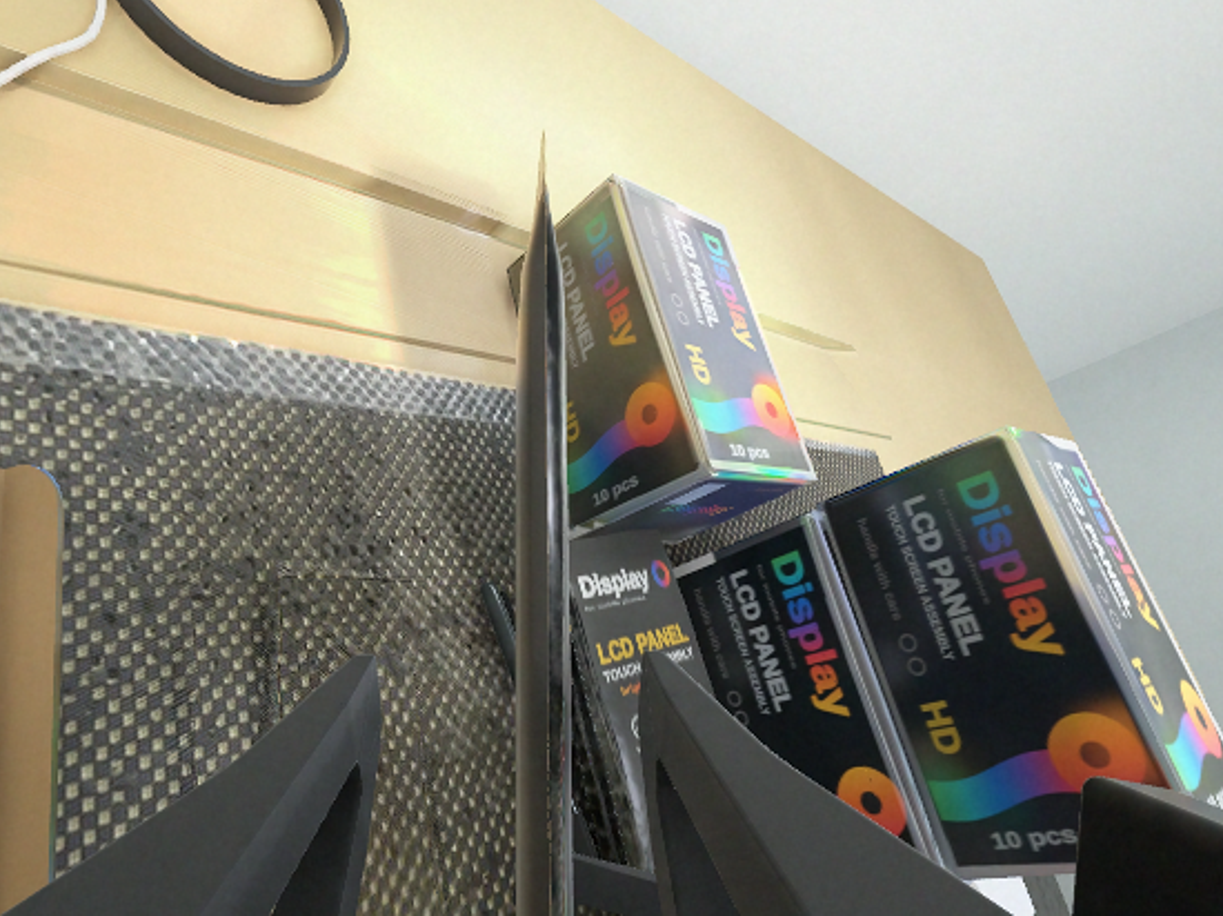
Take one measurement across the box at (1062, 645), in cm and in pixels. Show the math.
True size ≈ 13.2 cm
Endpoints: (889, 707), (1158, 611)
Size in pixels = √((1158 - 889)² + (707 - 611)²) = 286 px
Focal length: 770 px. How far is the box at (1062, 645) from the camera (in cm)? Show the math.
Distance = focal length × true size / size in pixels = 770 × 13.2 / 286 = 35.5 cm
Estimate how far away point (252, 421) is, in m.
0.33
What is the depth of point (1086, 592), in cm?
31.5
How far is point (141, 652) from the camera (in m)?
0.27
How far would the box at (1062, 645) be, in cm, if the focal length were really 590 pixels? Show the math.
Distance = focal length × true size / size in pixels = 590 × 13.2 / 286 = 27.2 cm
